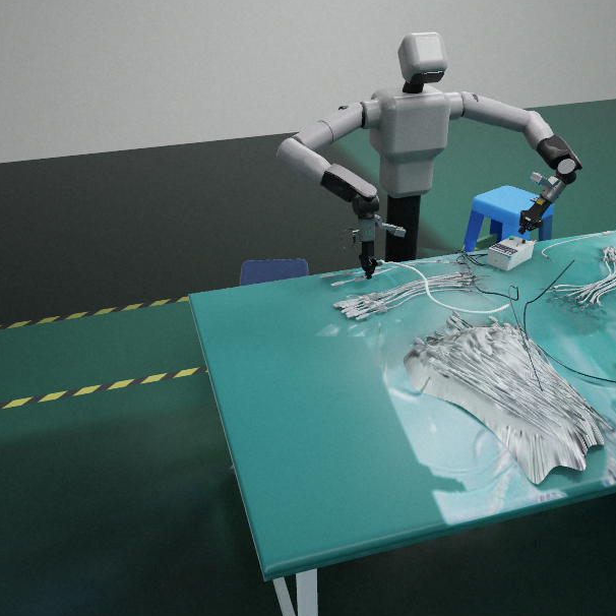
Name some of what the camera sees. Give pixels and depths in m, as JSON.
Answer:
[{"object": "white control box", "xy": [520, 248], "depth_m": 2.424}]

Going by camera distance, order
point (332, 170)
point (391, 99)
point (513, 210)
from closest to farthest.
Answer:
point (332, 170) < point (391, 99) < point (513, 210)

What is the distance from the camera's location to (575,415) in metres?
1.673

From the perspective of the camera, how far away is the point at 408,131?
2.437 m

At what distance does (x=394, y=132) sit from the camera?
7.959 ft

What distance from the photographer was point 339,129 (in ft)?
7.772

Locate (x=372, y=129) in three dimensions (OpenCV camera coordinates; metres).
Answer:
(0.240, -0.664, 2.535)

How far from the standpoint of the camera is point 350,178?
7.254 ft

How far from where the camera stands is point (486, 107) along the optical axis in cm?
252.6

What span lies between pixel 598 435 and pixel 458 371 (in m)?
0.385

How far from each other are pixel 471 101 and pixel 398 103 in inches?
12.12

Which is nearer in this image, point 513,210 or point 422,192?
point 422,192

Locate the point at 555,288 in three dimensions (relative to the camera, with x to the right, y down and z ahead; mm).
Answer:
(825, -66, 2270)

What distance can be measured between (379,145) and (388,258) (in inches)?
19.26

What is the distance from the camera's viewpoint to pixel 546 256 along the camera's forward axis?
97.66 inches

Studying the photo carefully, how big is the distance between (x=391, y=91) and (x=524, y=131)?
1.834 ft

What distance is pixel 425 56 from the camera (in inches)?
90.58

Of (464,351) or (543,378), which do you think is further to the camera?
(464,351)
